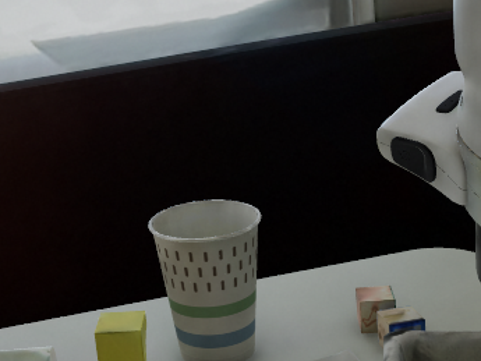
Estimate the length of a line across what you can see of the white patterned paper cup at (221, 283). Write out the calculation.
Actual size ≈ 7.1 cm
Edge pixels: (164, 283), (256, 283)
Size in pixels = 256 - 164 = 92 px
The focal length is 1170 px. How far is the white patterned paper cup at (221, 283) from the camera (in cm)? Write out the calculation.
Distance from the camera = focal length · actual size / size in pixels = 1170 · 7.1 / 92 = 90.3 cm
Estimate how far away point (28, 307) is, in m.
1.578
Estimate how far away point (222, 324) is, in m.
0.905
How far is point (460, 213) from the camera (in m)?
1.639
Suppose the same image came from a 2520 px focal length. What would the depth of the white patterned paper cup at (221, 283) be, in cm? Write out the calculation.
Distance from the camera = focal length · actual size / size in pixels = 2520 · 7.1 / 92 = 194.5 cm
